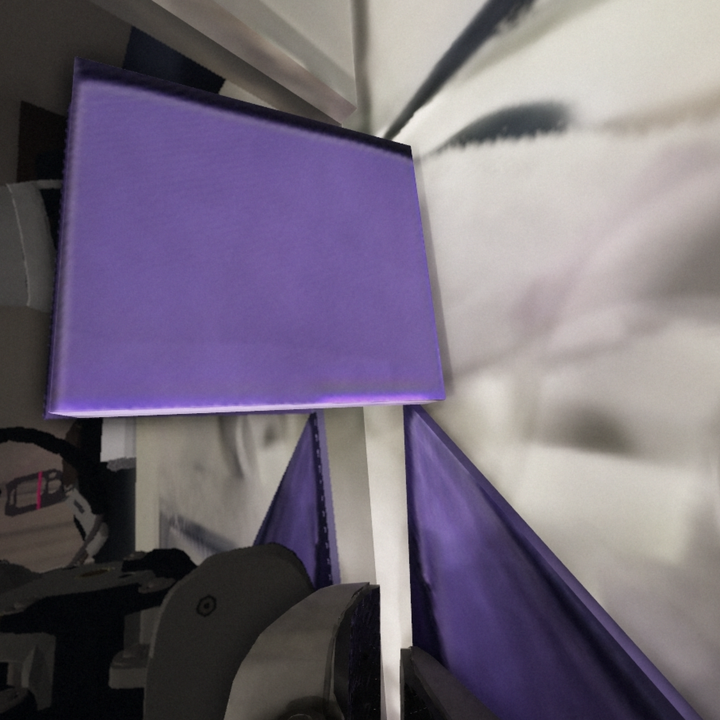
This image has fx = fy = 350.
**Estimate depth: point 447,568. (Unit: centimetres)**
about 8.6 cm

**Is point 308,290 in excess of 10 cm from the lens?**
no

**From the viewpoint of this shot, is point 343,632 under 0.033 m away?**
no

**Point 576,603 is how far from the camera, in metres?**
about 0.066 m

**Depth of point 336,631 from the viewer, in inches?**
about 2.5 in

